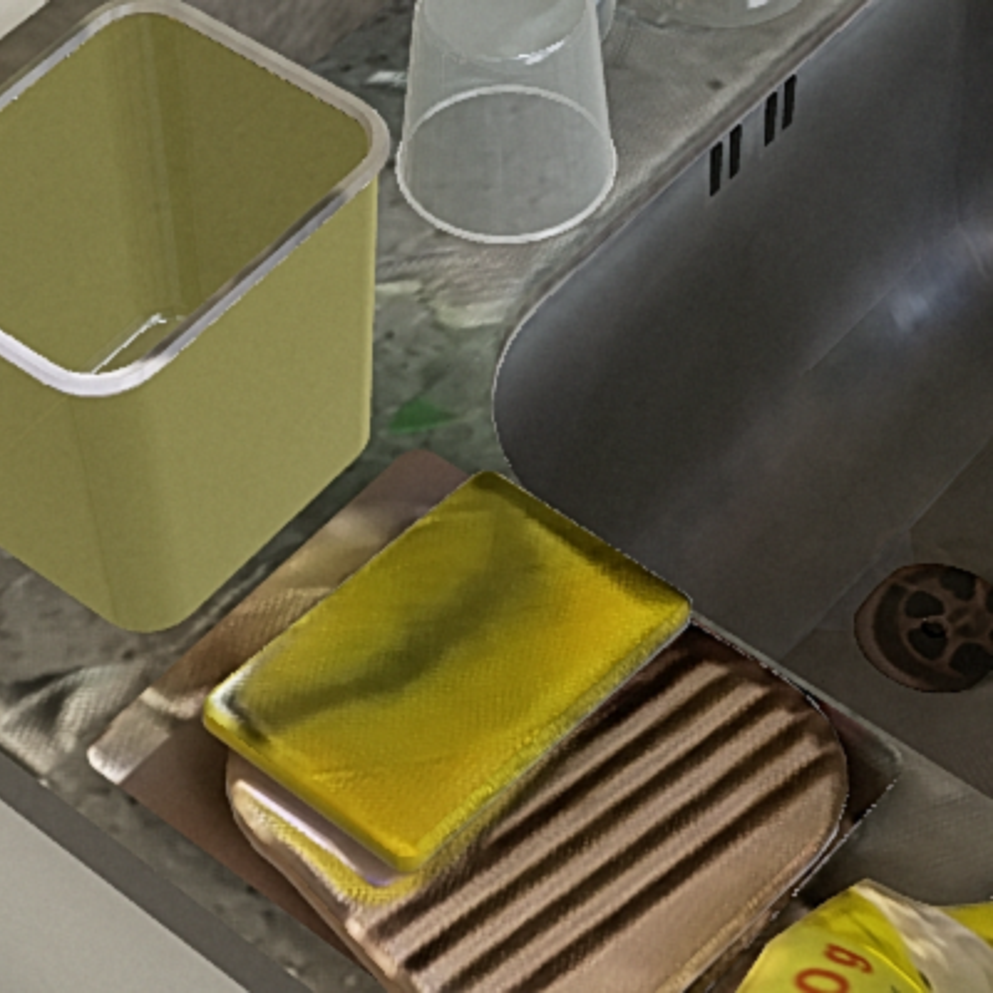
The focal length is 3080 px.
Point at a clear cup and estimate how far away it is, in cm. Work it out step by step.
Pixel: (534, 155)
Opposite edges: (405, 121), (608, 121)
Apparent size = 608 − 405 = 203 px
True size ≈ 6.3 cm
Distance from the camera = focal length × true size / apparent size = 3080 × 6.3 / 203 = 95.6 cm
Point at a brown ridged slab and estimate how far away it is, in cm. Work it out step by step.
Pixel: (659, 808)
Opposite edges: (315, 908), (846, 762)
Apparent size = √((846 − 315)² + (908 − 762)²) = 551 px
True size ≈ 14.6 cm
Distance from the camera = focal length × true size / apparent size = 3080 × 14.6 / 551 = 81.6 cm
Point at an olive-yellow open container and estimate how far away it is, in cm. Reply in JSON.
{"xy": [187, 175], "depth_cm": 91.3}
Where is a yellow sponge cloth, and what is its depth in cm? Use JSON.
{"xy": [512, 606], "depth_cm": 82.3}
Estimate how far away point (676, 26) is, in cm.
102.2
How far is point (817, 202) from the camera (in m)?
1.114
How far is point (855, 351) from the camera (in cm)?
116.9
